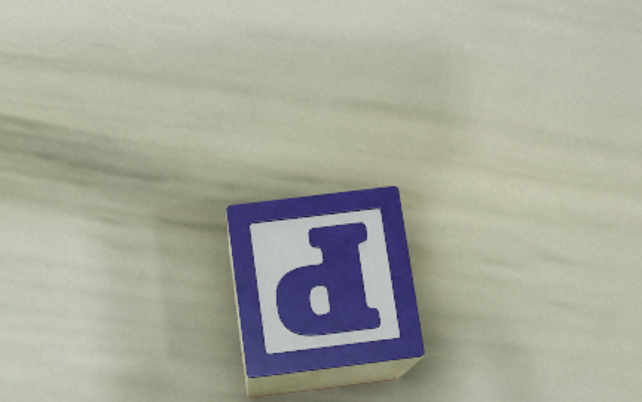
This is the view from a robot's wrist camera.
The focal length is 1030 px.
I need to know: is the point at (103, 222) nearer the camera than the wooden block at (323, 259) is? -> No
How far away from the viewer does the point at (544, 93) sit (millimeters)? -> 213 millimeters
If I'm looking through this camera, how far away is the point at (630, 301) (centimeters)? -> 20.1 centimeters
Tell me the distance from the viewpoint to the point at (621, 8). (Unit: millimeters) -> 220 millimeters
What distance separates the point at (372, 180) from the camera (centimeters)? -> 20.5 centimeters
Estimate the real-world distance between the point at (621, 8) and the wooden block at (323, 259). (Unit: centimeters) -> 9.4 centimeters
